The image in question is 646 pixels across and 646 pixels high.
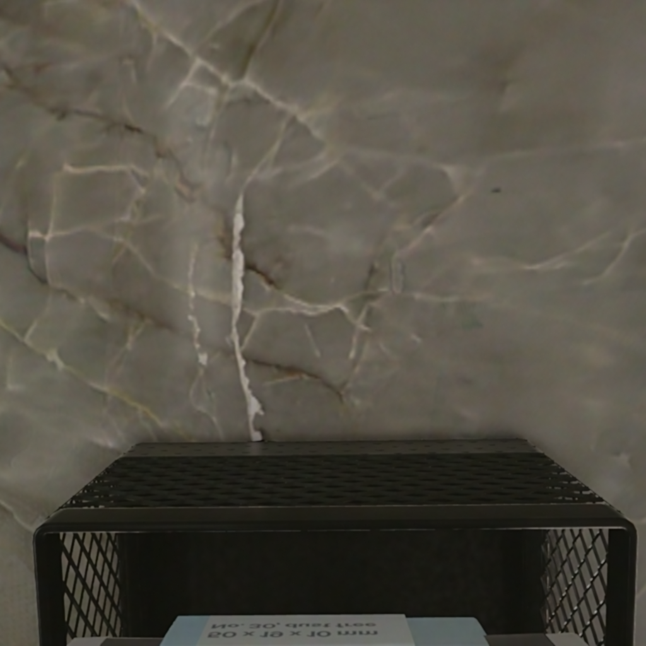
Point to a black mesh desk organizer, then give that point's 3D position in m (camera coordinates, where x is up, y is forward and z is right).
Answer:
[460, 515], at (-0.032, 0.078, 0.023)

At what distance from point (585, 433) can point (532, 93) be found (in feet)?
0.278

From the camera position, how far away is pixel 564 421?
11.8cm

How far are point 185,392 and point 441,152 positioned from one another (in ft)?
0.284

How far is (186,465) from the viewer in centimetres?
10.2

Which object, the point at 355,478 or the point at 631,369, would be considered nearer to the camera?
the point at 355,478

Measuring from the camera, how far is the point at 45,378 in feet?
0.384

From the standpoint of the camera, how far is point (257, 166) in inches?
4.43

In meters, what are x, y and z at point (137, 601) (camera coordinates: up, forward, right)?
(-0.070, 0.116, -0.047)

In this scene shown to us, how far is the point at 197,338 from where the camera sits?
0.116 meters

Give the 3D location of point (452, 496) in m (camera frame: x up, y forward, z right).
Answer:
(-0.032, 0.086, 0.024)

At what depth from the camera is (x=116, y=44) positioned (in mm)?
110

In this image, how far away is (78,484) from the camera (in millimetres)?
119

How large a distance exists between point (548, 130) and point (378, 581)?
0.120m

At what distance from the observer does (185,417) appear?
0.118 meters

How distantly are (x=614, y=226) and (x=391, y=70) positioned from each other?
0.217ft

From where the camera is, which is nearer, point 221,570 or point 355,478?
point 355,478
